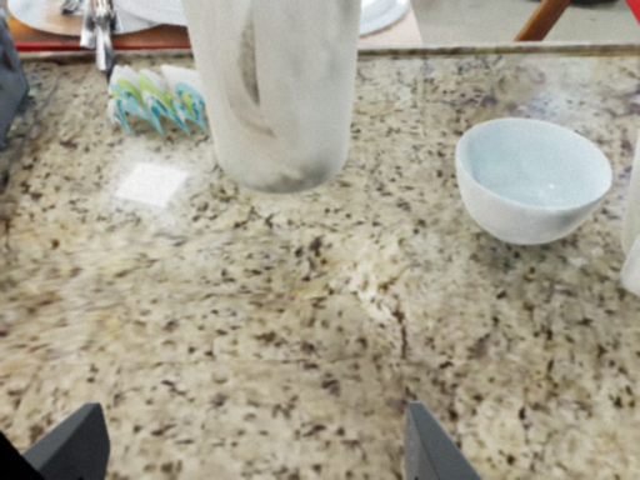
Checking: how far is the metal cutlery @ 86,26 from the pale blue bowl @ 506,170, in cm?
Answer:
55
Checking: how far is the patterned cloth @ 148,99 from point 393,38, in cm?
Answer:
35
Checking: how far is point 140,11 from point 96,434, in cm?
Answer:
78
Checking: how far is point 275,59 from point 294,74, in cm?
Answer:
2
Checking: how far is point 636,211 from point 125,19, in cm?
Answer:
65
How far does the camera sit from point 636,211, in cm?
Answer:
50
